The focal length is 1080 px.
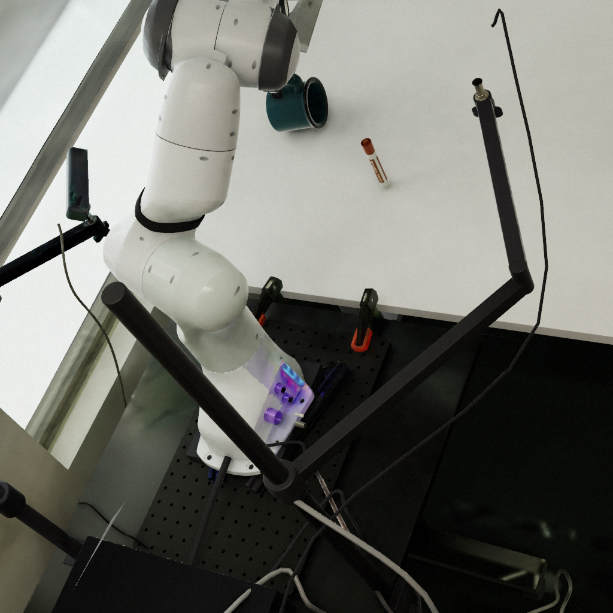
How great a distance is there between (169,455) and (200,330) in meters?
0.441

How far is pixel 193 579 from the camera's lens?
5.236ft

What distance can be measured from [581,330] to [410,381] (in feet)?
1.748

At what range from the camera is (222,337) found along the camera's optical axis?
1560mm

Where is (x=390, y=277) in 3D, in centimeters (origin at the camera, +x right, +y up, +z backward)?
(14.8, 5.2, -190.8)

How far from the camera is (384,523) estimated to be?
63.85 inches

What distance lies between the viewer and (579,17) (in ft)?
6.927

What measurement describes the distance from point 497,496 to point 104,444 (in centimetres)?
91.5

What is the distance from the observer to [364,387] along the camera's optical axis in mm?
1758

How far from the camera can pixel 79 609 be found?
163.9 cm

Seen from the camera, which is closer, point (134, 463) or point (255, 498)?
point (255, 498)

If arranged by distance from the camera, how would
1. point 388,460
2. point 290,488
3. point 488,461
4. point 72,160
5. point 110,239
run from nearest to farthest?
point 290,488, point 110,239, point 388,460, point 72,160, point 488,461

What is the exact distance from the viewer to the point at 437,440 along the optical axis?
5.474ft

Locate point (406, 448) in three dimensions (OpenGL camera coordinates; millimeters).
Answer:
(156, -222, -1681)

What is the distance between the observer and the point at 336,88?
2246mm

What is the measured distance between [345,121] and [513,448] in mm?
915

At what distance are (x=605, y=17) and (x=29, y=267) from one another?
119.1 centimetres

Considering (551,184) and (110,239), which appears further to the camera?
(551,184)

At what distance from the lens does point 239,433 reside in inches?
45.43

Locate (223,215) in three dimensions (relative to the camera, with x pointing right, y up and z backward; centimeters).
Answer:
(-16.6, 18.2, -214.9)

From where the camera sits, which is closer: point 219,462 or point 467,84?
point 219,462

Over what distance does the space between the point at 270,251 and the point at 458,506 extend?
87.0 cm

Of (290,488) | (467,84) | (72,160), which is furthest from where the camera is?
(467,84)
